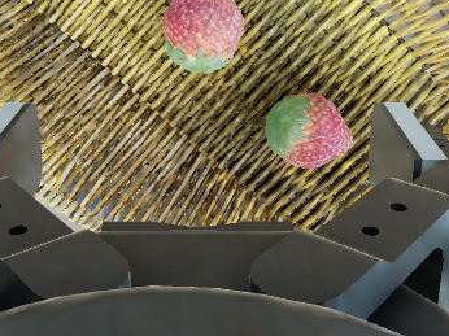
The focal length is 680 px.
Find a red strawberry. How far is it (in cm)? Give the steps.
Pixel: (315, 134)
Edge pixels: (285, 96), (324, 163)
Span in pixels = sqrt((324 - 285)^2 + (163 - 96)^2) = 78 px
Actual span ≈ 3.2 cm
Distance from the camera = focal length * actual span / span in pixels = 680 * 3.2 / 78 = 27.9 cm
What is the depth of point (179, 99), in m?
0.302
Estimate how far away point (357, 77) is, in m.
0.295
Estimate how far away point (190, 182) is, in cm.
31.2
